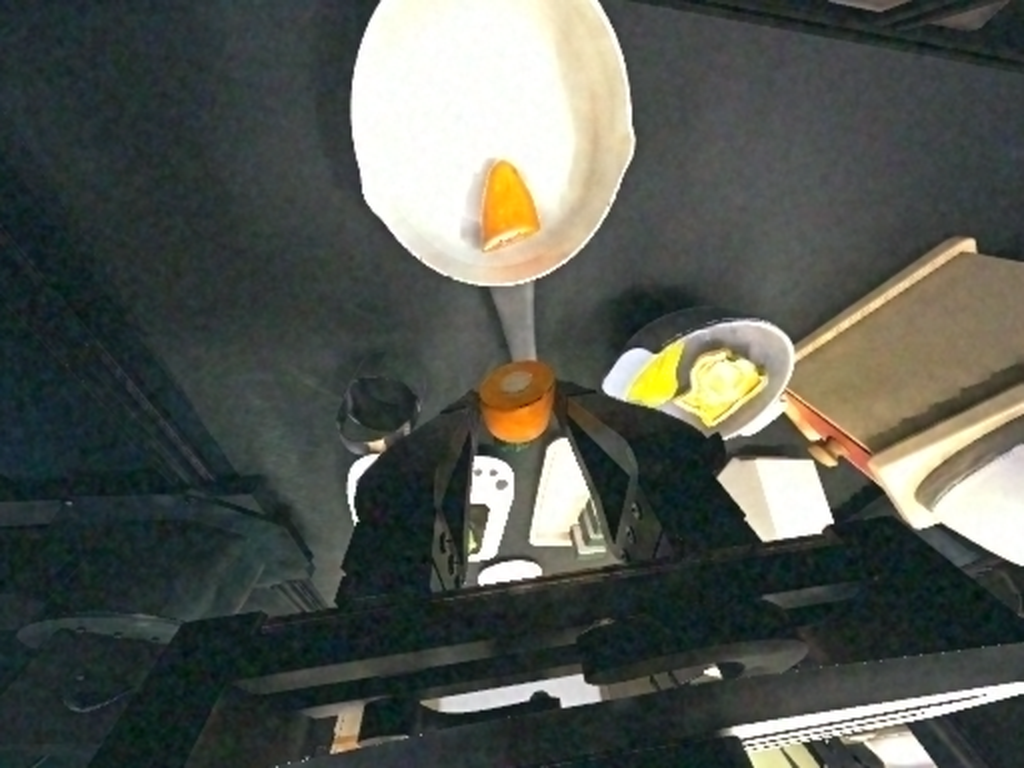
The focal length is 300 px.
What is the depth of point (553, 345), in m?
0.236
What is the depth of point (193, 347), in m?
0.207
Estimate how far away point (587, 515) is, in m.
0.376
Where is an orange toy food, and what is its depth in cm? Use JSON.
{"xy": [509, 397], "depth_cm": 12.9}
